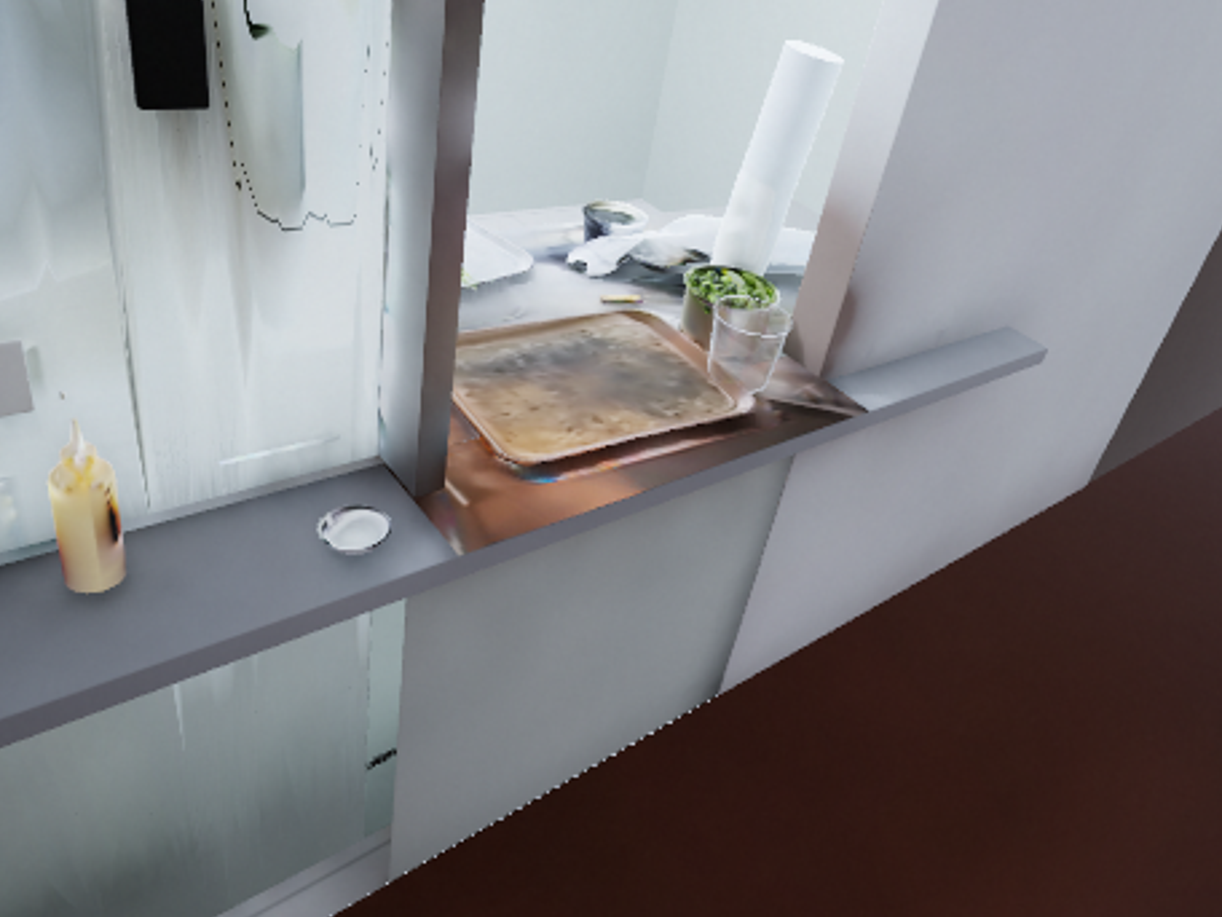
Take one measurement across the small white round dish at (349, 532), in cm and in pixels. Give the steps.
True size ≈ 7.7 cm
Opposite edges: (319, 529), (390, 529)
Size in the image = 390 − 319 = 71 px
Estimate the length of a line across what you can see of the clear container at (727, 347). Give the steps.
True size ≈ 11.3 cm
Opposite edges: (713, 333), (779, 352)
Size in the image = √((779 − 713)² + (352 − 333)²) = 69 px
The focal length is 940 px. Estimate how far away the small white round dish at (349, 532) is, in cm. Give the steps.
Distance = focal length × true size / size in the image = 940 × 7.7 / 71 = 101.9 cm
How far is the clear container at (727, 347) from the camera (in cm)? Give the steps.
Distance = focal length × true size / size in the image = 940 × 11.3 / 69 = 153.9 cm
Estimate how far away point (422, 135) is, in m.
0.961
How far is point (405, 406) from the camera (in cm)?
113.5
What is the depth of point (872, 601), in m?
2.448
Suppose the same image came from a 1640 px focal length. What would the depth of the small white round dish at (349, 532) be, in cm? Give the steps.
Distance = focal length × true size / size in the image = 1640 × 7.7 / 71 = 177.9 cm
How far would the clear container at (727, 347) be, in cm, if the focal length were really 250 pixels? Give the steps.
Distance = focal length × true size / size in the image = 250 × 11.3 / 69 = 40.9 cm
